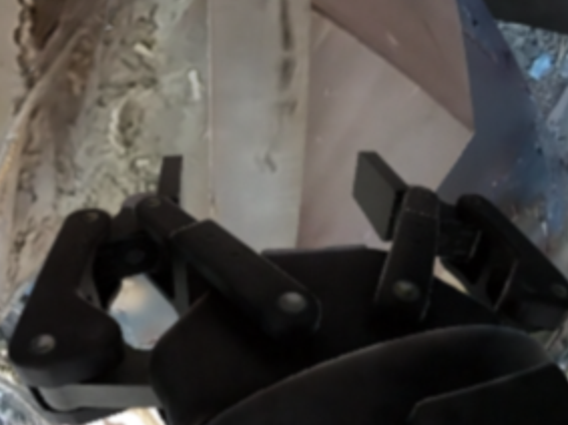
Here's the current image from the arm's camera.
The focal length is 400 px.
Query: How much depth separates pixel (255,87) from pixel (328,203)? Tell me briefly.
Result: Close to 65 mm.
Query: How far away from the viewer does pixel (388,123) sit? Tell me briefly.
Result: 228 mm from the camera.
Query: What distance is pixel (221,171) from the camera at? Tell me briefly.
Result: The depth is 201 mm.
Query: So is pixel (63,199) further from the camera than 400 mm, would you say? (Y/N)
Result: N.
Query: Pixel (29,355) — depth? Tell me briefly.
Result: Close to 61 mm.
